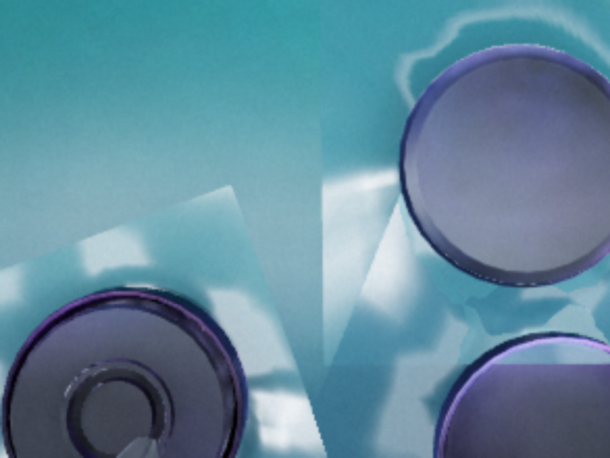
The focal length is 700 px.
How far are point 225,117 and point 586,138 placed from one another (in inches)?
3.76

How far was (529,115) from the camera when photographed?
0.176m

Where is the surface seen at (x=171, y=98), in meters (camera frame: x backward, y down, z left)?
(-0.194, -0.036, 0.037)

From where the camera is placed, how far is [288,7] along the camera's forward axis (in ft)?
0.629

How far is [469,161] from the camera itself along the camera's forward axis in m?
0.178

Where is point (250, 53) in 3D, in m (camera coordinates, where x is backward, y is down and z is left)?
(-0.193, -0.049, 0.015)

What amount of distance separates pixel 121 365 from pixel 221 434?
0.030 meters

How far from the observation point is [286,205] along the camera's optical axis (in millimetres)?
193

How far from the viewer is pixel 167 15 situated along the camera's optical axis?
7.63 inches

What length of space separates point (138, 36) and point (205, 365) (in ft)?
0.299

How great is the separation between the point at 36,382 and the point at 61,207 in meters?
0.046

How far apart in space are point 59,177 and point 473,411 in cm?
12.9

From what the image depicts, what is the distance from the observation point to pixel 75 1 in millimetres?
195

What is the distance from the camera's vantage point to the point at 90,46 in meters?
0.195

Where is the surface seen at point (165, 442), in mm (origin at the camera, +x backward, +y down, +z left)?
(-180, 52, 34)

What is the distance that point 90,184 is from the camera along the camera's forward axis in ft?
0.644

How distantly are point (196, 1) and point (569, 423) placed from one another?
0.499 feet

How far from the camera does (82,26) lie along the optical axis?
0.641 feet
